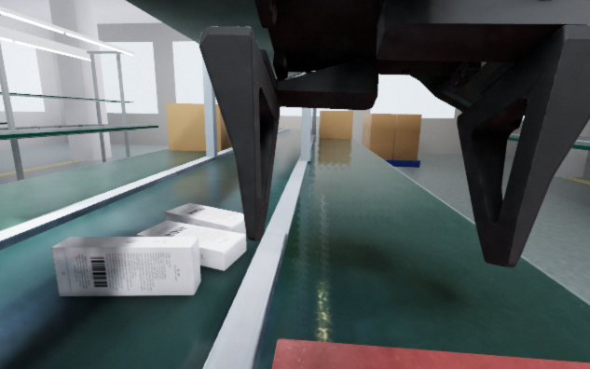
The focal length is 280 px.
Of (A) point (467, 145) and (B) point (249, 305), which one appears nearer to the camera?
(A) point (467, 145)

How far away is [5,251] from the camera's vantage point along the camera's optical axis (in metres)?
0.43

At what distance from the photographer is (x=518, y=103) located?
103mm

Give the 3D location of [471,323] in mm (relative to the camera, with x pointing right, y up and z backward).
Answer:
(183, -144, -299)

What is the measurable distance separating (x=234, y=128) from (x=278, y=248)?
0.35 meters

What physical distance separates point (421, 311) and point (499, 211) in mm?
246

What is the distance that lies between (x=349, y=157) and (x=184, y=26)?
96.2 cm

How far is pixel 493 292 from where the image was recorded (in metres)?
0.35

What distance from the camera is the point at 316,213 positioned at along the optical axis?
0.61 meters

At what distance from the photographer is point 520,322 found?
0.991 feet

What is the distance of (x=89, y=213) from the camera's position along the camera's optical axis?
586 millimetres

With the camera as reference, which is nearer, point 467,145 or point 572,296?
point 467,145

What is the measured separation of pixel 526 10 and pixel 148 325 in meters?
0.36

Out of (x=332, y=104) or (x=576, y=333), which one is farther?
(x=576, y=333)

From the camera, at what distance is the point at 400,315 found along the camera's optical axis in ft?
1.01

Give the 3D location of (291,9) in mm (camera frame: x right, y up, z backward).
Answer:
(-2, 74, -113)

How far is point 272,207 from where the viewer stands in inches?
25.70
